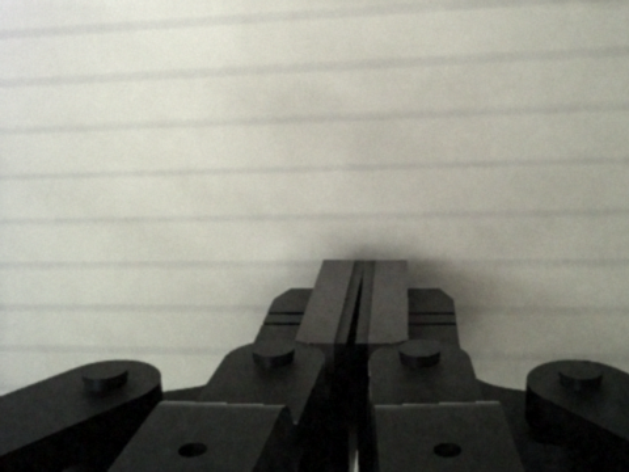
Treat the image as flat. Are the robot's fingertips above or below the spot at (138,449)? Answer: above
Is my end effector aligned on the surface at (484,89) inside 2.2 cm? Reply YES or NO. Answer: NO
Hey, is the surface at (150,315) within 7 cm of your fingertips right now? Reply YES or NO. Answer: YES
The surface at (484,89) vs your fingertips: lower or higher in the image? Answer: higher
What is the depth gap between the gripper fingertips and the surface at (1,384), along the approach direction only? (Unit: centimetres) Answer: about 2.4 cm
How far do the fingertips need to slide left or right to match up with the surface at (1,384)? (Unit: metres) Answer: 0.070 m left
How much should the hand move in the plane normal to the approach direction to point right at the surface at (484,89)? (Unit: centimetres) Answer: 1.8 cm right, then 3.8 cm up
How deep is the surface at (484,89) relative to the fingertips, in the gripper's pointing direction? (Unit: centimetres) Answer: about 0.5 cm
